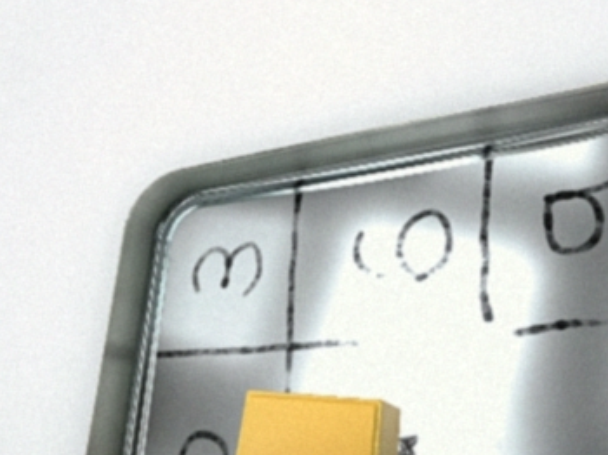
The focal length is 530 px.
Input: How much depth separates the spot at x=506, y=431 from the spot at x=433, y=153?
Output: Around 0.034 metres deeper.
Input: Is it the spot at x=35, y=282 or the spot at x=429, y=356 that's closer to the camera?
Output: That's the spot at x=429, y=356.
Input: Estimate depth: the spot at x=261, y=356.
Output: I'd say 0.160 metres.
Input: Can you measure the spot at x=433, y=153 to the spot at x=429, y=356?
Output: 0.061 metres
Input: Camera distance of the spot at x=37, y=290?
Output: Around 0.214 metres.
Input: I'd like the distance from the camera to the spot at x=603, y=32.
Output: The spot at x=603, y=32 sits about 0.148 metres away.
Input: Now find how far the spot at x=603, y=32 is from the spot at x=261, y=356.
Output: That's roughly 0.143 metres.
